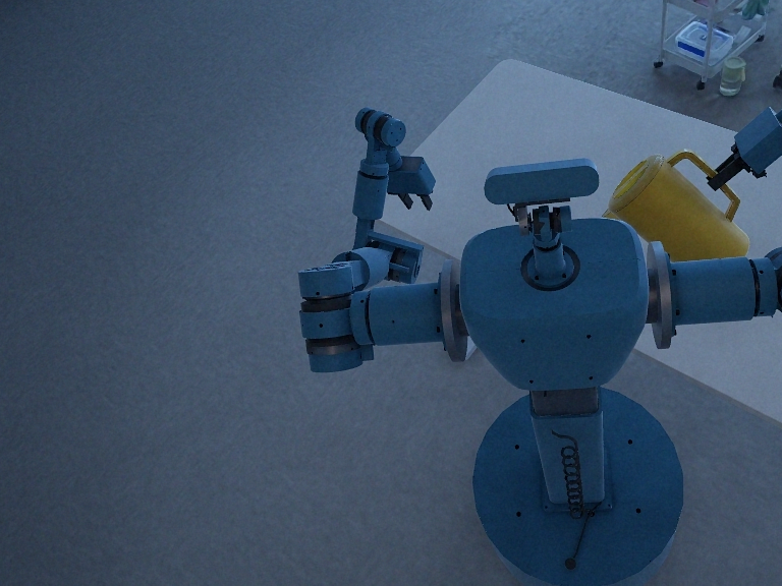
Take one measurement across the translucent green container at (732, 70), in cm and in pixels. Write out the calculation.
Physical size ≈ 15.8 cm
Edge pixels: (731, 95), (733, 55)
Size in pixels = √((733 - 731)² + (95 - 55)²) = 40 px
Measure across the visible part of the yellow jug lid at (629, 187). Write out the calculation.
Physical size ≈ 14.6 cm
Edge pixels: (608, 209), (661, 155)
Size in pixels = √((661 - 608)² + (209 - 155)²) = 76 px
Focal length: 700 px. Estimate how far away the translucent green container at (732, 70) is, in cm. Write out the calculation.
Depth = focal length · physical size / size in pixels = 700 · 15.8 / 40 = 276.5 cm
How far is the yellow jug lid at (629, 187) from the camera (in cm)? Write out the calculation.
Depth = focal length · physical size / size in pixels = 700 · 14.6 / 76 = 134.5 cm
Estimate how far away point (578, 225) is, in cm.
112.5
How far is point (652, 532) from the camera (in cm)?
177.5
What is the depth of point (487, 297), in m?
1.079
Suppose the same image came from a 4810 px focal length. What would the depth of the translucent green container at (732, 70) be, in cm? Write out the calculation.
Depth = focal length · physical size / size in pixels = 4810 · 15.8 / 40 = 1900.0 cm
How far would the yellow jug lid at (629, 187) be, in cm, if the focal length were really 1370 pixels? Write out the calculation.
Depth = focal length · physical size / size in pixels = 1370 · 14.6 / 76 = 263.2 cm
